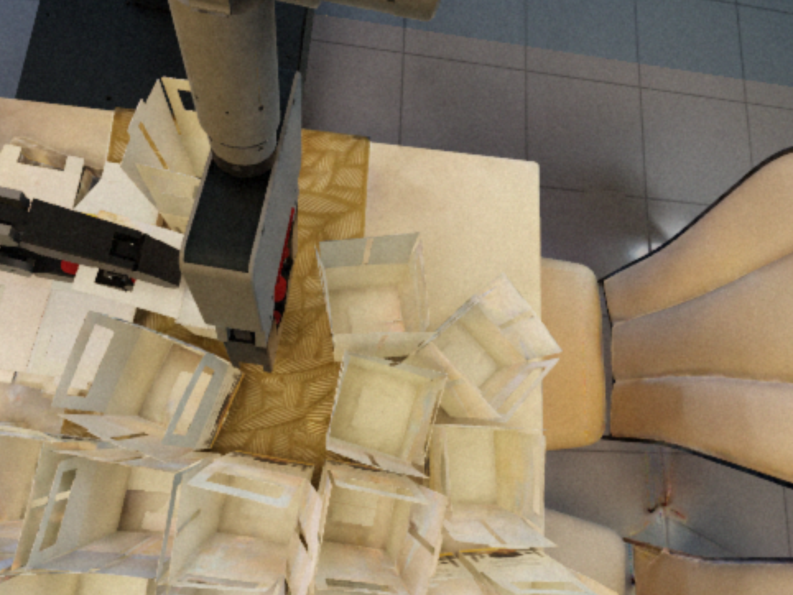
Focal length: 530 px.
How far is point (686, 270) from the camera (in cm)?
83.6
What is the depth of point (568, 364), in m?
1.028
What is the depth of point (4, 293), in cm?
62.9
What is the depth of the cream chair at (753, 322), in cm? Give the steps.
Actual size ≈ 44.0 cm
Edges: (729, 468), (783, 149)
Size in the image = √((783 - 729)² + (468 - 149)²) = 324 px
Depth = focal length · actual size / size in the image = 530 · 44.0 / 324 = 72.0 cm
